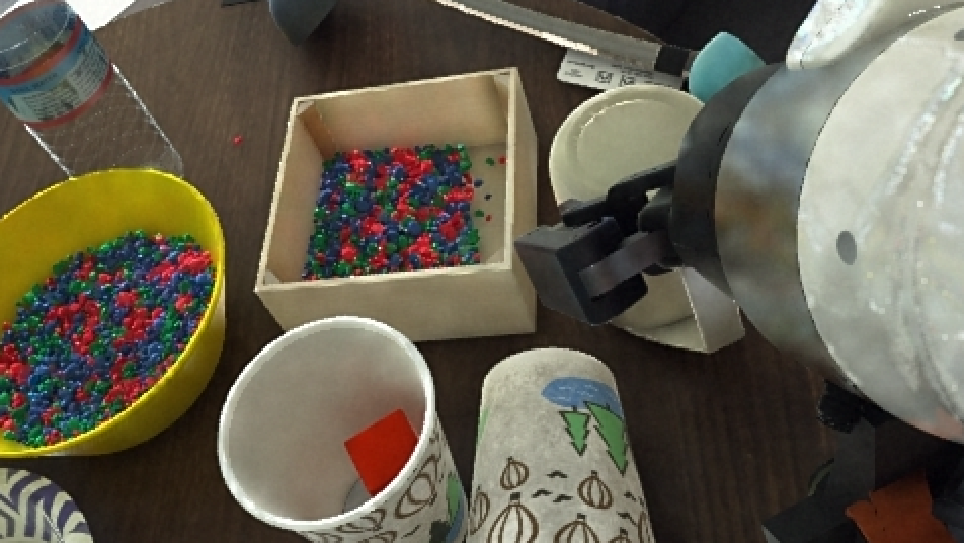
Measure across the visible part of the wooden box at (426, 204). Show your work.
Real span ≈ 14.2 cm
Edge pixels: (271, 204), (536, 204)
Span in pixels = 536 - 271 = 265 px
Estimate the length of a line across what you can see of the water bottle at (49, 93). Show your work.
Real span ≈ 6.1 cm
Edge pixels: (18, 118), (104, 51)
Span in pixels = √((104 - 18)² + (118 - 51)²) = 109 px
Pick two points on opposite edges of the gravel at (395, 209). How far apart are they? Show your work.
Real span ≈ 9.0 cm
Edge pixels: (316, 217), (469, 203)
Span in pixels = √((469 - 316)² + (217 - 203)²) = 154 px
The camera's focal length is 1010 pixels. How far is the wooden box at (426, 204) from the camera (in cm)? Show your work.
Distance = focal length · real span / span in pixels = 1010 · 14.2 / 265 = 54.1 cm
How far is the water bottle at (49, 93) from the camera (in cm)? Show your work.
Distance = focal length · real span / span in pixels = 1010 · 6.1 / 109 = 56.5 cm
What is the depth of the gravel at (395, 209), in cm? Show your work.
Distance = focal length · real span / span in pixels = 1010 · 9.0 / 154 = 59.0 cm
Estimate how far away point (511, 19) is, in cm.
61.9
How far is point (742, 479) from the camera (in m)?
0.448
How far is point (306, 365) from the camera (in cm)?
43.0
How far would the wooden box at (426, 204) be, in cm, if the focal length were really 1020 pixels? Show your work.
Distance = focal length · real span / span in pixels = 1020 · 14.2 / 265 = 54.7 cm
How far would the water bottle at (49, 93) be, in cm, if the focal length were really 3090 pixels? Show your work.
Distance = focal length · real span / span in pixels = 3090 · 6.1 / 109 = 172.9 cm
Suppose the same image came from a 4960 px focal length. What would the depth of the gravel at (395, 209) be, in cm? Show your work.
Distance = focal length · real span / span in pixels = 4960 · 9.0 / 154 = 289.9 cm
